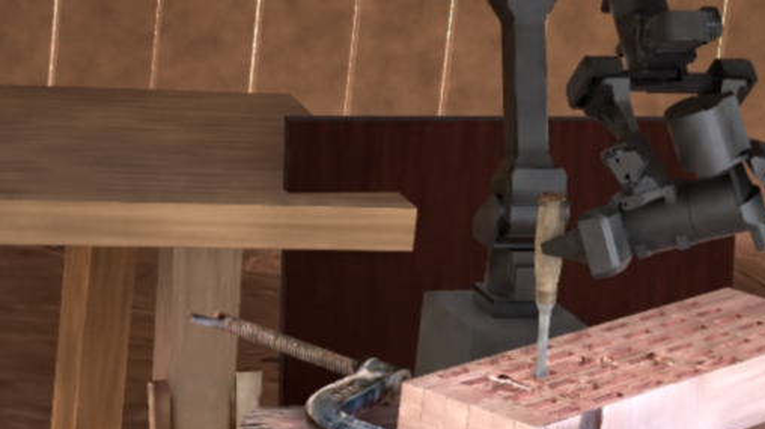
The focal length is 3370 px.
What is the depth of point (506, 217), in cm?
360.2
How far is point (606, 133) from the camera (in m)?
4.376
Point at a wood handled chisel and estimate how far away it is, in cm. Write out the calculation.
Location: (551, 226)
Edge pixels: (542, 377), (552, 191)
Apparent size = √((552 - 542)² + (377 - 191)²) = 186 px
True size ≈ 18.3 cm
Depth = focal length · true size / apparent size = 3370 · 18.3 / 186 = 331.6 cm
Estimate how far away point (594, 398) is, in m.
3.172
